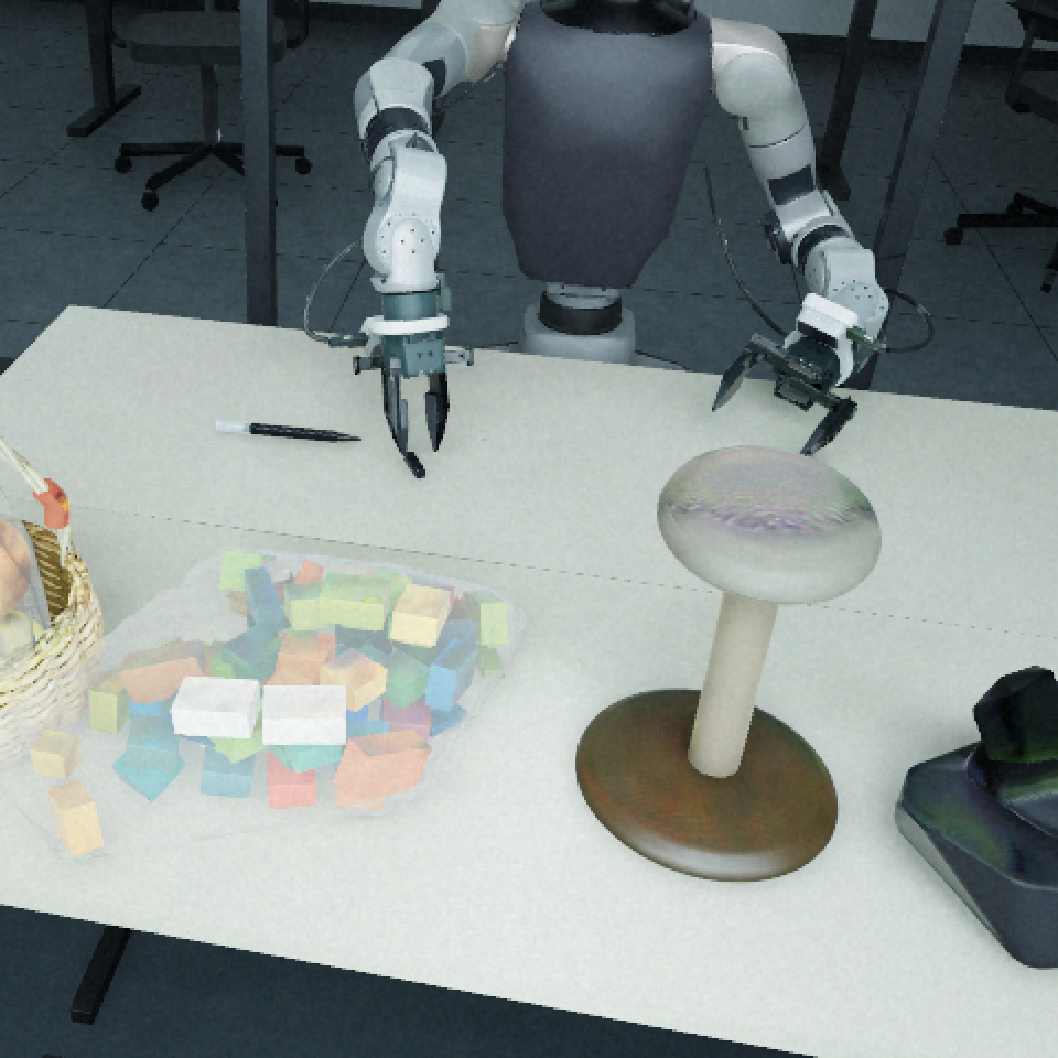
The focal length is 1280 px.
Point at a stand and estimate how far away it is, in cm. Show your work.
Pixel: (724, 514)
Edge pixels: (692, 876), (761, 445)
Span in pixels = sqrt((761 - 692)^2 + (876 - 445)^2) = 436 px
Physical span ≈ 26.1 cm
Depth = focal length * physical span / span in pixels = 1280 * 26.1 / 436 = 76.6 cm
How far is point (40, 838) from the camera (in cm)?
79.0
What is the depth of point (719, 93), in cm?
128.8
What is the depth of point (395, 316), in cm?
110.8
